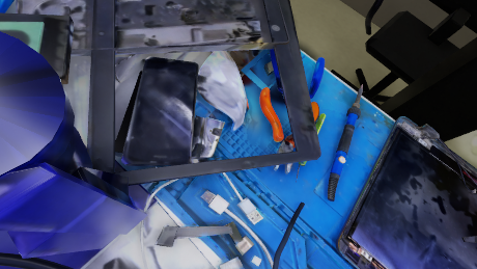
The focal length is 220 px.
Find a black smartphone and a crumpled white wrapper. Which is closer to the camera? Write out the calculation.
Black smartphone: at (166, 80), depth ≈ 25.6 cm
Crumpled white wrapper: at (221, 65), depth ≈ 28.7 cm
Depths: 25.6 < 28.7
Closer to the camera: black smartphone
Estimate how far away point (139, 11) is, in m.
0.265
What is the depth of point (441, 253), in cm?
25.3
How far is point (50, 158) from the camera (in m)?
0.081
